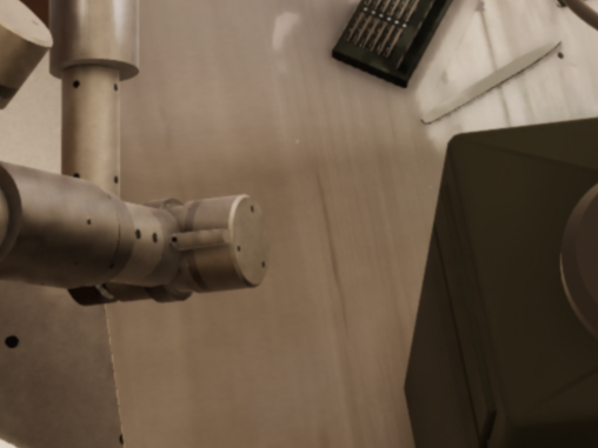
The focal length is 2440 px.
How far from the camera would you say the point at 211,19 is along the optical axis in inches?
71.77

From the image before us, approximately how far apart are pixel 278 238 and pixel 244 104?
114mm

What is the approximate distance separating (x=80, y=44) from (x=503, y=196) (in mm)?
359

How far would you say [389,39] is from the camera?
5.927 feet

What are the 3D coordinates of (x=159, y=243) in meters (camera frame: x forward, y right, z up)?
(1.505, -0.086, -0.012)

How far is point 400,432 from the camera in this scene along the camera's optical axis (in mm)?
1669

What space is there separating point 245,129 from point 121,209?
331 mm

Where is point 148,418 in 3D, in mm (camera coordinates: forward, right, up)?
(1668, -102, -132)

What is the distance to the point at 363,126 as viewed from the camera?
178.4cm

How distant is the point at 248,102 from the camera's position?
1790 millimetres

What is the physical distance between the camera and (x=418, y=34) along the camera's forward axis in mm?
1819

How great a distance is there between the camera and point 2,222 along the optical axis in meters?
1.335

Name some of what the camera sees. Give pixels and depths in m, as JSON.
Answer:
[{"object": "black screwdriver bit case", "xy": [412, 19], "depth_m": 1.815}]

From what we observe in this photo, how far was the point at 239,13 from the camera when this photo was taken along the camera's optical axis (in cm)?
182.7
